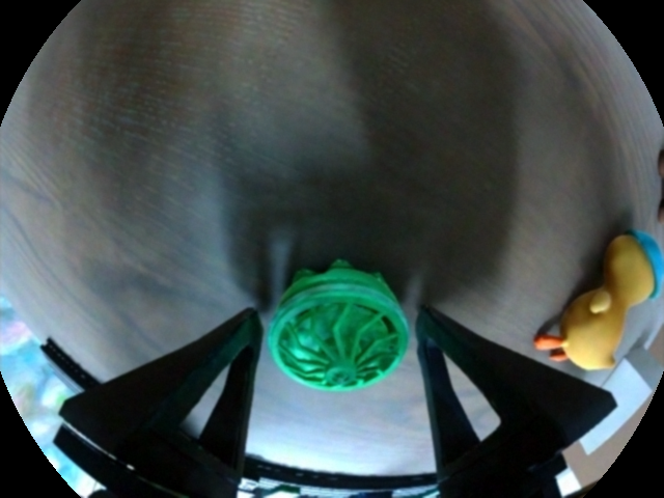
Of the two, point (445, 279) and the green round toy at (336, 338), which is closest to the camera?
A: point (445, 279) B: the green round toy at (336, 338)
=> B
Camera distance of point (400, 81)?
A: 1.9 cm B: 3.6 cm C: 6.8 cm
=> C
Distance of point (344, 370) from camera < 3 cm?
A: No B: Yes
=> A
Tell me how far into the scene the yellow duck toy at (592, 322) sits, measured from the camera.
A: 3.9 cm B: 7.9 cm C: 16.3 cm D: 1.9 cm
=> B
